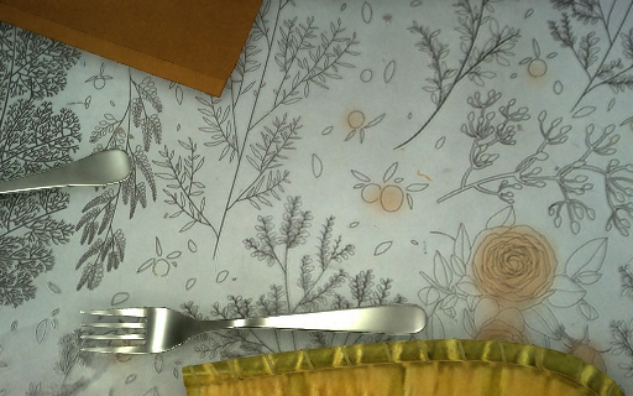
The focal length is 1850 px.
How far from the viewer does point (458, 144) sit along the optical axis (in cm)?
87.6

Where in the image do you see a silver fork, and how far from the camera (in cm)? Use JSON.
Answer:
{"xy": [403, 322], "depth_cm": 85.3}

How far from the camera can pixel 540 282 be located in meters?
0.857

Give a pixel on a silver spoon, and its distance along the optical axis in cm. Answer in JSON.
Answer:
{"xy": [111, 166], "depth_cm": 88.2}

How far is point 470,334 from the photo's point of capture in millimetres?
854

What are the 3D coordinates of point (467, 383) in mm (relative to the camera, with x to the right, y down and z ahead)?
(68, 83, 826)

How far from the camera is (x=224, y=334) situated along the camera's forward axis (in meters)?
0.862

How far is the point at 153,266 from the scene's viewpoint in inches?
34.33

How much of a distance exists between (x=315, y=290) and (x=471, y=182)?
0.293ft

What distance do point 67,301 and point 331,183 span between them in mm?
137

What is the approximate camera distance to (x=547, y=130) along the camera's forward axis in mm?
875

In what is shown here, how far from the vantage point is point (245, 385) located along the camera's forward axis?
2.699 feet

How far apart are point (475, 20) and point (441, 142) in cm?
6.3

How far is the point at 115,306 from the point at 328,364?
0.116 metres

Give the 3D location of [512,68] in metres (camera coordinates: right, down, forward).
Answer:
(0.094, -0.062, 0.883)

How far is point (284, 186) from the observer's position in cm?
87.7
